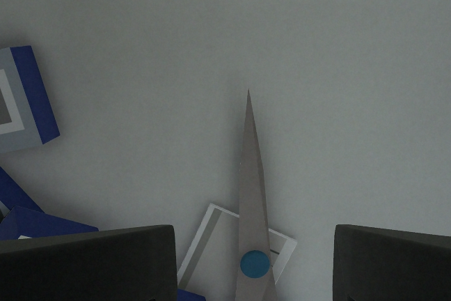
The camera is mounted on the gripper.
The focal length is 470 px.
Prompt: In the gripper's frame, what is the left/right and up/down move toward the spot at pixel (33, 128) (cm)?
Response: left: 6.8cm / up: 1.0cm

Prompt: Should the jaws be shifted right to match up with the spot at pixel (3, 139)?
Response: no

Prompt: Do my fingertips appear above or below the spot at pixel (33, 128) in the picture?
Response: below

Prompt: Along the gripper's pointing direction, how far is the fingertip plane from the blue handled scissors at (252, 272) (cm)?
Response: 6.5cm

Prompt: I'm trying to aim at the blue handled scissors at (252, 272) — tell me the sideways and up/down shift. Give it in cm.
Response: left: 0.3cm / down: 3.9cm

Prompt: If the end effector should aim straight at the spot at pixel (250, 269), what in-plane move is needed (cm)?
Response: left: 0.3cm / down: 3.8cm

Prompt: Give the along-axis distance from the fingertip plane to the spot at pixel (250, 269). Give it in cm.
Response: 6.5cm

